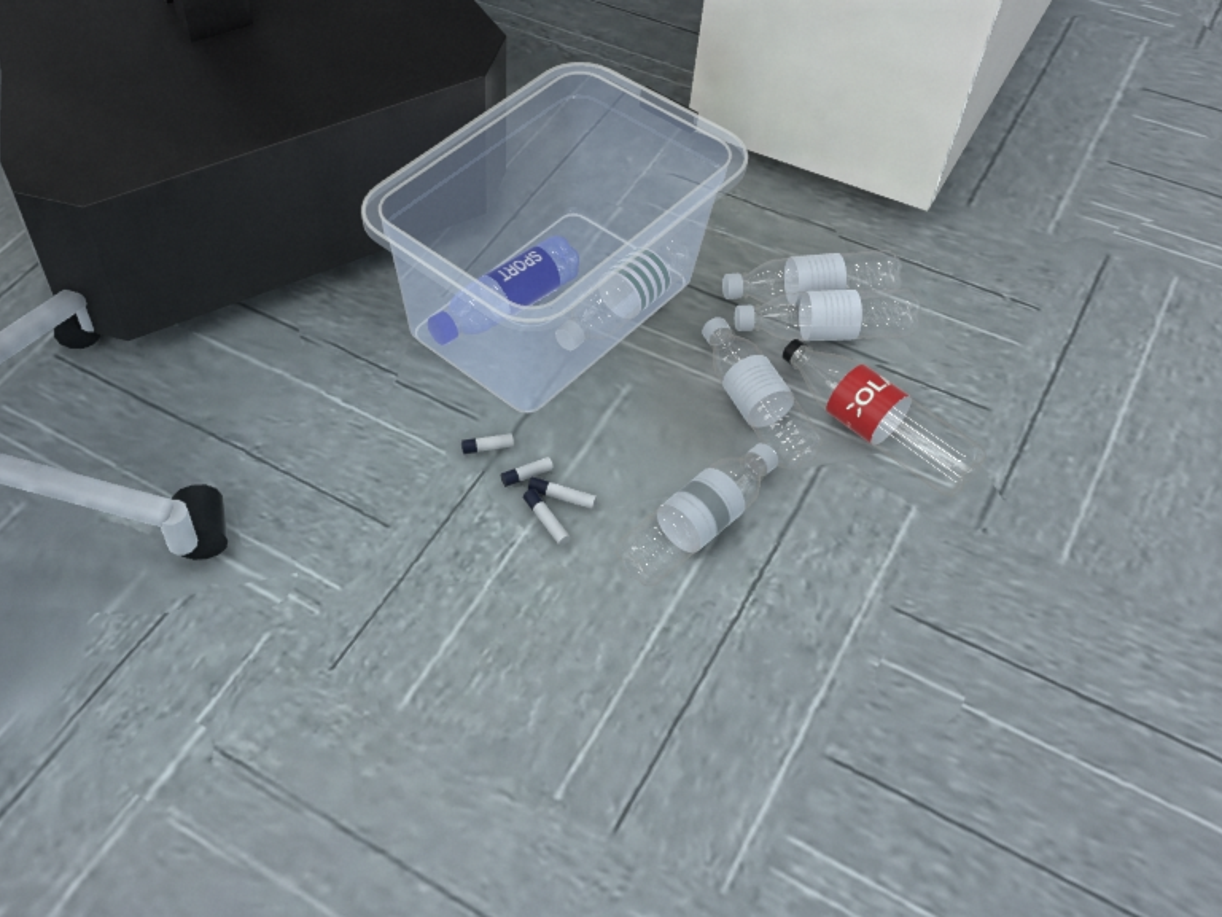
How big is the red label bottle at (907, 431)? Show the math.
Physical span ≈ 23.9 cm
Edge pixels: (794, 352), (973, 478)
Span in pixels = √((973 − 794)² + (478 − 352)²) = 219 px
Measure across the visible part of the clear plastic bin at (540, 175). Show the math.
Physical span ≈ 41.7 cm
Edge pixels: (412, 335), (685, 106)
Span in pixels = √((685 − 412)² + (335 − 106)²) = 356 px
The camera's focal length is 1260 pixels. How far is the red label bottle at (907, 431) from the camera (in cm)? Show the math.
Depth = focal length × physical span / span in pixels = 1260 × 23.9 / 219 = 137.5 cm
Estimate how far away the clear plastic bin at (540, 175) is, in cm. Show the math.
Depth = focal length × physical span / span in pixels = 1260 × 41.7 / 356 = 147.6 cm
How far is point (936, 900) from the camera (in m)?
1.110
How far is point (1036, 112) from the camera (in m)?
1.776
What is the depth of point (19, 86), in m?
1.486
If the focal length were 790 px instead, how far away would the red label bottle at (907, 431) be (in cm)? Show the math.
Depth = focal length × physical span / span in pixels = 790 × 23.9 / 219 = 86.2 cm
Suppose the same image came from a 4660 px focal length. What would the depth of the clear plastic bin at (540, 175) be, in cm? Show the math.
Depth = focal length × physical span / span in pixels = 4660 × 41.7 / 356 = 545.8 cm
